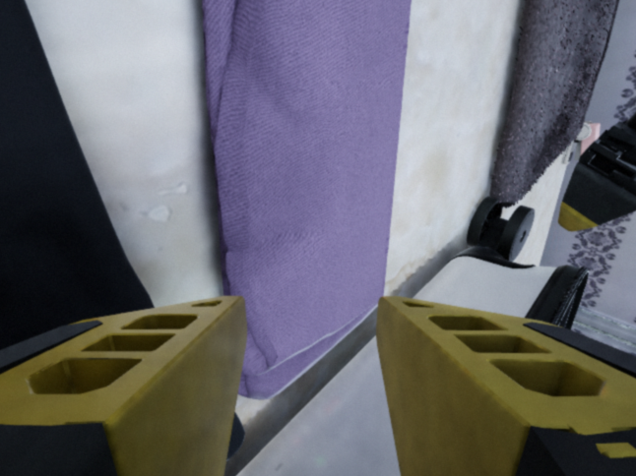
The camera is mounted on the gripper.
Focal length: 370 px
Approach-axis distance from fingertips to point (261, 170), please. 0.063 meters along the approach axis.
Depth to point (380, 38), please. It's about 0.173 meters away.
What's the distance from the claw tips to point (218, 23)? About 0.098 meters straight-line.
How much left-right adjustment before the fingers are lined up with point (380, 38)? From here, 0.034 meters right.
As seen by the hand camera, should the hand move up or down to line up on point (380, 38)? Head up to aim at point (380, 38).
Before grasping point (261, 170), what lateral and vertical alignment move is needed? 0.019 meters left and 0.024 meters up in the gripper frame.
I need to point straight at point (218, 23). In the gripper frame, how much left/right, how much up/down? The sideways and vertical offset from the gripper's axis to point (218, 23) is 0.030 meters left and 0.075 meters up.
